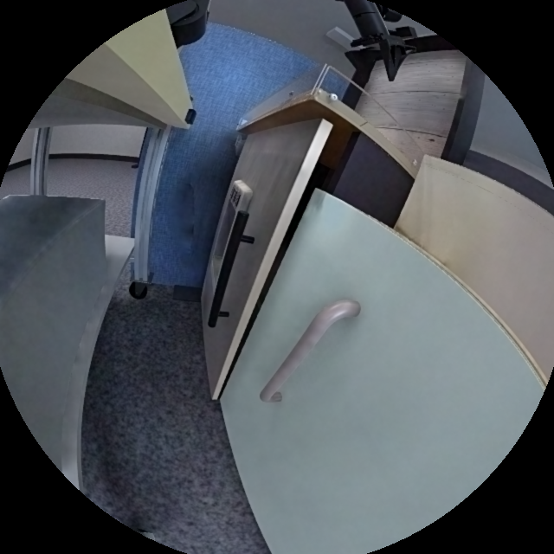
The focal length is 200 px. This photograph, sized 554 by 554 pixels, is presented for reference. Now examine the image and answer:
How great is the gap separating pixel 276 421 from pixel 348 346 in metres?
0.123

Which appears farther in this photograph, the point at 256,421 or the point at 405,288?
the point at 256,421

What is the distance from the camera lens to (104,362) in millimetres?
314

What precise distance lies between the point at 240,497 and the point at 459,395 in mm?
422

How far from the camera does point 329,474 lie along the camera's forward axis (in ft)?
0.301

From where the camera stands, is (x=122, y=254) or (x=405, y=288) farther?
(x=122, y=254)

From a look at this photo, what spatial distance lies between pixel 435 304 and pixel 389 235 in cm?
4.4

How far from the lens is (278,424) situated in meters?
0.161

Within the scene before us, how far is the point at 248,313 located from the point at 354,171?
0.185 m

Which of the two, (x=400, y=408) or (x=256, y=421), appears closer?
(x=400, y=408)

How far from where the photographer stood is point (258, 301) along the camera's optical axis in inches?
11.30

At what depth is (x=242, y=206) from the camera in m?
0.256

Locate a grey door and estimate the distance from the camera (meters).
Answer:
[281,156], 0.185 meters

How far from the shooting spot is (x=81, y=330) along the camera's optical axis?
7.26 inches

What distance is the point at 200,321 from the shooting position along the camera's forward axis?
55.9cm

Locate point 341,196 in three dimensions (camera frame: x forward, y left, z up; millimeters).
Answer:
(163, -58, 72)

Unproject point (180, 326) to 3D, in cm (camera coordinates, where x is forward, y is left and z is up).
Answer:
(51.1, 27.3, -14.1)

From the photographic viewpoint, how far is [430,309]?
0.070m
